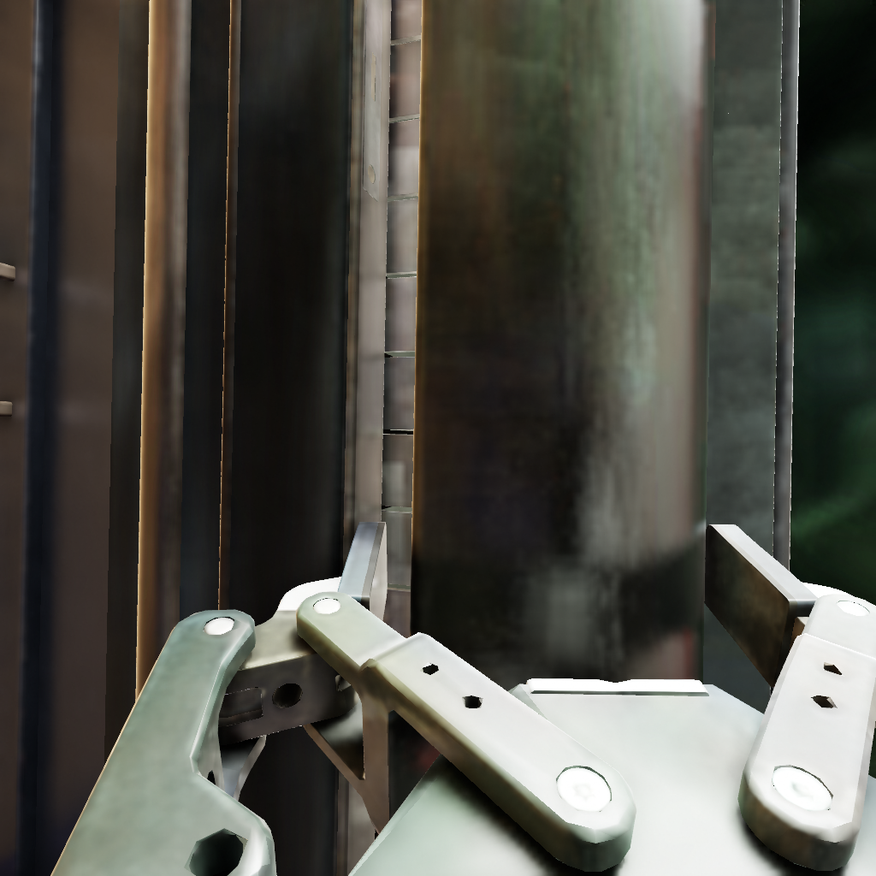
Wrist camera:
Input: Is point [746, 94] found on the right side of the jaws from the camera's view? Write 1 for yes and 0 for no.
Output: 1
Input: Which direction along each gripper axis, and how far, to get the fingertips on point [757, 218]?
Output: Right by 201 millimeters, up by 108 millimeters, forward by 283 millimeters.
Input: left or right of the jaws: point [777, 520]
Output: Right.
Input: In the wrist cam view, is point [746, 94] up or down from where the gripper points, and by how much?
Output: Up by 194 millimeters.
Input: How much further along its pointing direction must the tool tip go to reach the level of point [777, 520]?
Output: Approx. 219 millimeters.
